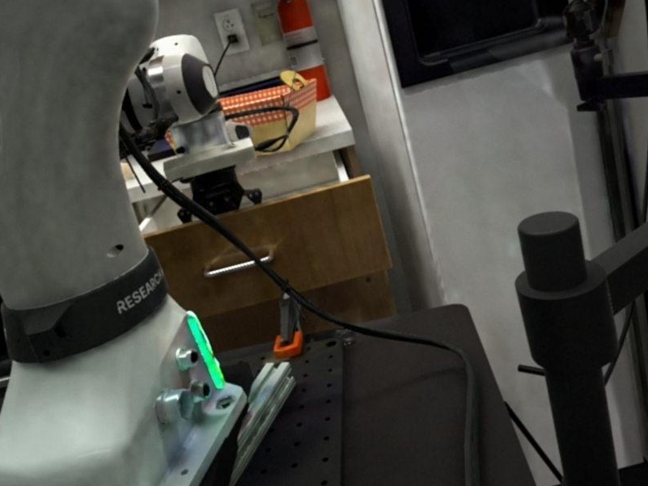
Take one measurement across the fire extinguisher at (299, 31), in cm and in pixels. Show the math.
Real size ≈ 8.5 cm
Edges: (283, 36), (314, 27)
Size in the image = √((314 − 283)² + (36 − 27)²) = 32 px
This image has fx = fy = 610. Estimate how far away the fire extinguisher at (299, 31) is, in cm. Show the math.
Distance = focal length × real size / size in the image = 610 × 8.5 / 32 = 162.0 cm
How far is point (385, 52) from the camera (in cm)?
100.2
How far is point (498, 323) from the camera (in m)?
1.08
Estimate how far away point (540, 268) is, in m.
0.28
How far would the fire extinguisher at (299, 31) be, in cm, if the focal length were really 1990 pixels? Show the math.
Distance = focal length × real size / size in the image = 1990 × 8.5 / 32 = 528.6 cm
